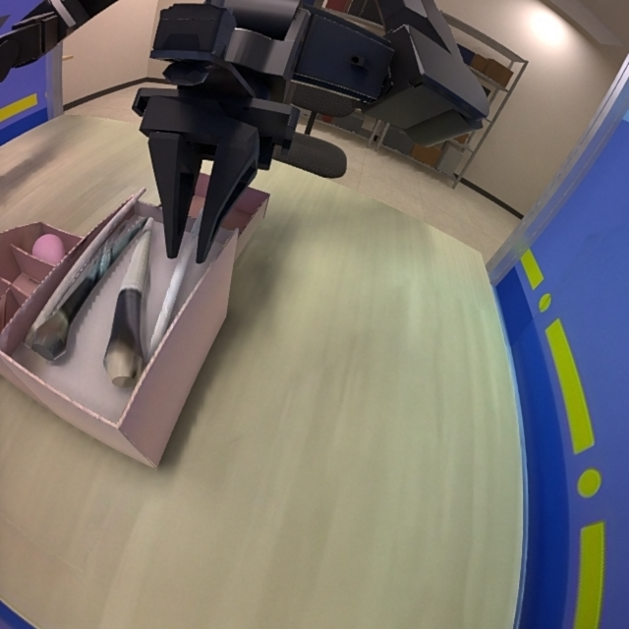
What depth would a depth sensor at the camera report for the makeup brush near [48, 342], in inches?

4.9 inches

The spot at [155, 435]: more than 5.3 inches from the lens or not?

Yep

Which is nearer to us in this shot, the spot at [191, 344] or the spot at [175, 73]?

The spot at [175, 73]

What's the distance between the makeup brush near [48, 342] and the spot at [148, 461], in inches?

4.1 inches

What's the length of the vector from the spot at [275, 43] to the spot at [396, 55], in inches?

7.1 inches

